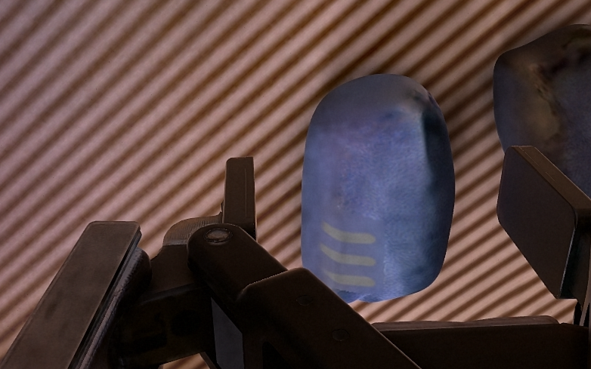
### Order the surface at 218,272 and the surface at 85,73 by distance to the camera: which is closest? Use a full sentence.
Of the surface at 85,73 and the surface at 218,272, the one nearer the lens is the surface at 218,272.

### Range to the blue rolled socks at pixel 394,241? Use a full sentence.
The blue rolled socks at pixel 394,241 is at a depth of 22.2cm.

### Range to the surface at 478,100? Use a full sentence.
Relative to the camera, the surface at 478,100 sits at a depth of 24.6cm.

### What's the depth to the surface at 388,121? Use a full sentence.
Looking through the camera, the surface at 388,121 is about 20.7cm away.

### How far from the camera would you say the surface at 122,26 is? Use a full sentence.
Along the camera's viewing axis, the surface at 122,26 is 22.7cm out.

